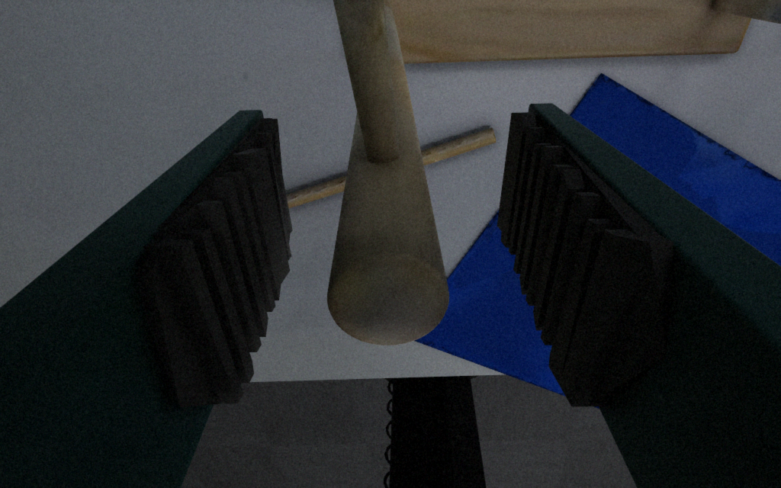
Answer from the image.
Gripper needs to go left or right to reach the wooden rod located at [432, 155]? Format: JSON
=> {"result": "right"}
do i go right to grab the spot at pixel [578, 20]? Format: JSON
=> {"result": true}
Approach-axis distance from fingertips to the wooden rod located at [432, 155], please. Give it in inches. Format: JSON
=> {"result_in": 13.1}
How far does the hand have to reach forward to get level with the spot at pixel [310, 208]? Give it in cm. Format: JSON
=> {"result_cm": 35.7}
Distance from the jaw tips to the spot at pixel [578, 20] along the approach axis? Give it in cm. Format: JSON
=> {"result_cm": 32.8}
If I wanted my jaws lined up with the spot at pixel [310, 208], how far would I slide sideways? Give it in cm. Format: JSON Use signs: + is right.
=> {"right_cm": -9.2}
